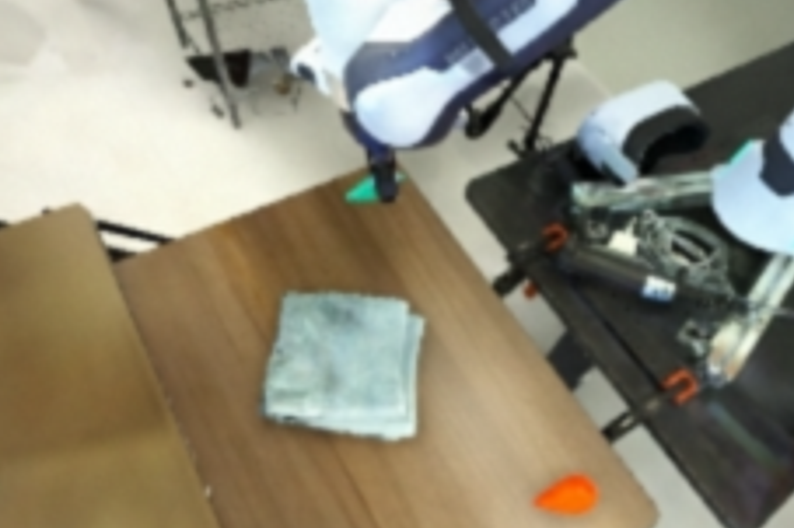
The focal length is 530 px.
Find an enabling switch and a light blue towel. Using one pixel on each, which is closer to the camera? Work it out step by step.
Enabling switch: pixel (578, 257), depth ≈ 73.7 cm
Light blue towel: pixel (327, 340), depth ≈ 66.0 cm
Compare the depths: 66.0 < 73.7
Answer: light blue towel
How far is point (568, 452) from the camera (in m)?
0.649
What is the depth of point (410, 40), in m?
0.395
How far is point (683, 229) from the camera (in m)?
0.836
